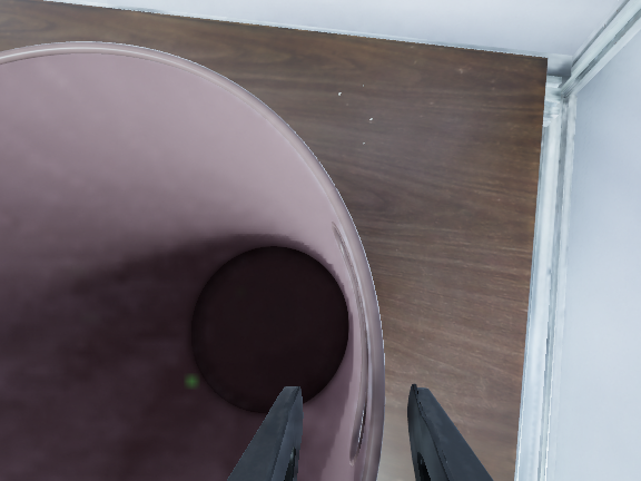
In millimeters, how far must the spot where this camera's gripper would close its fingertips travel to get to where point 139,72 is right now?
143

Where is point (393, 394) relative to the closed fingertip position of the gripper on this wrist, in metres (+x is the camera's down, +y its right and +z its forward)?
(0.122, 0.072, 0.245)

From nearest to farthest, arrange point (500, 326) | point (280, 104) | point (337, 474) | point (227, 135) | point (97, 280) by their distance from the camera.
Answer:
point (337, 474) < point (227, 135) < point (97, 280) < point (500, 326) < point (280, 104)

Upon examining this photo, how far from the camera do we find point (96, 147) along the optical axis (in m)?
0.173

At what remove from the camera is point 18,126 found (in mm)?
149

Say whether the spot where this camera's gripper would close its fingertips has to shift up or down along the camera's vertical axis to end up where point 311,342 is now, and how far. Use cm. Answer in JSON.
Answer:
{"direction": "down", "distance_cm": 6.9}

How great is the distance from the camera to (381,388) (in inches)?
3.09

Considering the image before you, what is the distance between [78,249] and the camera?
0.225m

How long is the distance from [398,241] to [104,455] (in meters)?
0.321

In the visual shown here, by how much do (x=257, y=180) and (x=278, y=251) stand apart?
0.657 ft

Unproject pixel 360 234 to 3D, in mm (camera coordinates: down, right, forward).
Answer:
(-8, 52, 381)

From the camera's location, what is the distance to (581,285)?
0.354 metres

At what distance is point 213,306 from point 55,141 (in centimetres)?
25.4

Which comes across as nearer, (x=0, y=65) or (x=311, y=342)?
(x=0, y=65)

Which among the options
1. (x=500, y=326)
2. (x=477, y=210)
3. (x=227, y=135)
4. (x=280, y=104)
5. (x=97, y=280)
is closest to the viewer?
(x=227, y=135)

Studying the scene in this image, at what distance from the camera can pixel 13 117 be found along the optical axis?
0.475 feet

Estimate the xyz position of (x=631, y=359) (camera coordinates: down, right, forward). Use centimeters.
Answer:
(11.0, 29.0, 27.0)

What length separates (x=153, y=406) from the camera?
278mm

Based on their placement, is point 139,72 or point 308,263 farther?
point 308,263

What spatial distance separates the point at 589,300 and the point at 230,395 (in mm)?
424

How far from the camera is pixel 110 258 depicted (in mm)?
251

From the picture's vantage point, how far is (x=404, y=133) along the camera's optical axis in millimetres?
404

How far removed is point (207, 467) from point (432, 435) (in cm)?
24.0

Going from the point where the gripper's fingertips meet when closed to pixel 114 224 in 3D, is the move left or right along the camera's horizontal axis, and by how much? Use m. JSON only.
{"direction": "left", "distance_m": 0.157}

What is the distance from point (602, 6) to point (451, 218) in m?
0.303

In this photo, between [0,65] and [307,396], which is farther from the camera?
[307,396]

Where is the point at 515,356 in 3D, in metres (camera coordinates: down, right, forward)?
(0.128, 0.217, 0.328)
